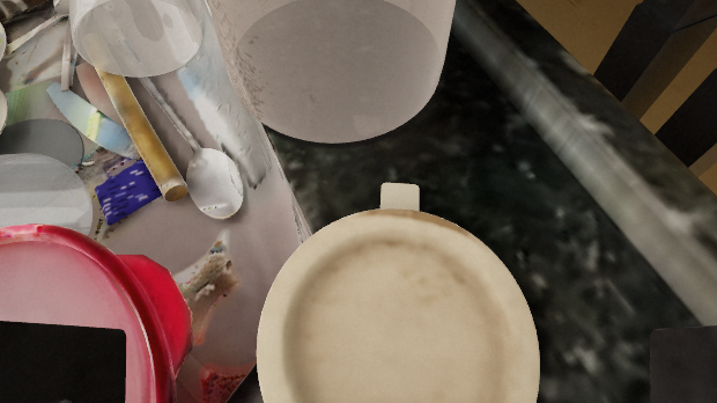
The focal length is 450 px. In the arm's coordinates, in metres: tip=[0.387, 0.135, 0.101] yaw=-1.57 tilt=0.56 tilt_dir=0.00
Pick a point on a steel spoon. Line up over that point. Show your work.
Steel spoon: at (213, 185)
Where the gripper would land: (378, 397)
Error right in the image: about -0.103 m
Error up in the image: about 0.135 m
Image right, in the arm's axes = (cos(yaw), sin(yaw)) = (cos(-1.57), sin(-1.57)) = (0.001, -1.000)
Image up, in the arm's axes = (-sin(yaw), cos(yaw)) = (1.000, 0.001)
Move = error right * image right + error up * image up = -0.103 * (0.001, -1.000) + 0.135 * (1.000, 0.001) = (0.135, 0.103) m
Goal = tip + move = (0.387, 0.135) + (0.135, 0.103) = (0.522, 0.238) m
Length of the move = sqrt(0.135^2 + 0.103^2) = 0.170 m
Lined up before the move (within 0.02 m)? 0.170 >= 0.02, so no
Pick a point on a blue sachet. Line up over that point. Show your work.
Blue sachet: at (118, 202)
Where the gripper would land: (378, 397)
Error right in the image: about -0.160 m
Error up in the image: about 0.122 m
Image right, in the arm's axes = (cos(yaw), sin(yaw)) = (cos(-1.57), sin(-1.57)) = (0.001, -1.000)
Image up, in the arm's axes = (-sin(yaw), cos(yaw)) = (1.000, 0.001)
Move = error right * image right + error up * image up = -0.160 * (0.001, -1.000) + 0.122 * (1.000, 0.001) = (0.122, 0.160) m
Goal = tip + move = (0.387, 0.135) + (0.122, 0.160) = (0.509, 0.295) m
Length of the move = sqrt(0.122^2 + 0.160^2) = 0.201 m
Lined up before the move (within 0.02 m)? 0.201 >= 0.02, so no
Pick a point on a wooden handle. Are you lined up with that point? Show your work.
Wooden handle: at (160, 174)
Where the gripper would land: (378, 397)
Error right in the image: about -0.133 m
Error up in the image: about 0.136 m
Image right, in the arm's axes = (cos(yaw), sin(yaw)) = (cos(-1.57), sin(-1.57)) = (0.001, -1.000)
Image up, in the arm's axes = (-sin(yaw), cos(yaw)) = (1.000, 0.001)
Move = error right * image right + error up * image up = -0.133 * (0.001, -1.000) + 0.136 * (1.000, 0.001) = (0.136, 0.133) m
Goal = tip + move = (0.387, 0.135) + (0.136, 0.133) = (0.523, 0.268) m
Length of the move = sqrt(0.136^2 + 0.133^2) = 0.190 m
Lined up (within 0.02 m)? 0.190 >= 0.02, so no
